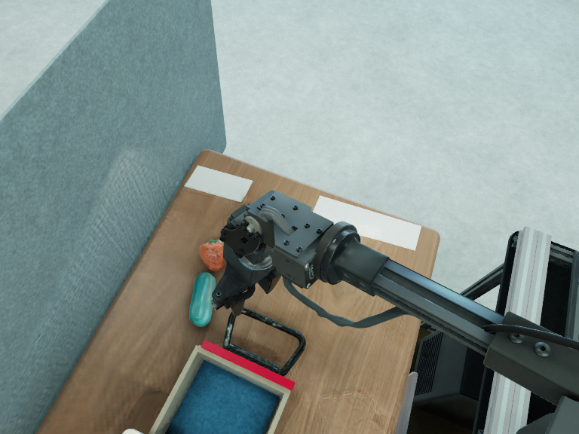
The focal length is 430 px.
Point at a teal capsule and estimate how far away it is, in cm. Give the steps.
Pixel: (202, 297)
Opposite edges: (198, 326), (207, 272)
Span in pixels = sqrt((207 - 198)**2 + (326 - 272)**2) = 55 px
True span ~ 7.0 cm
Distance = focal length * true span / span in pixels = 430 * 7.0 / 55 = 54.7 cm
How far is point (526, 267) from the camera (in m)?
0.593
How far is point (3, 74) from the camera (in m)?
1.575
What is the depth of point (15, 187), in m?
0.342
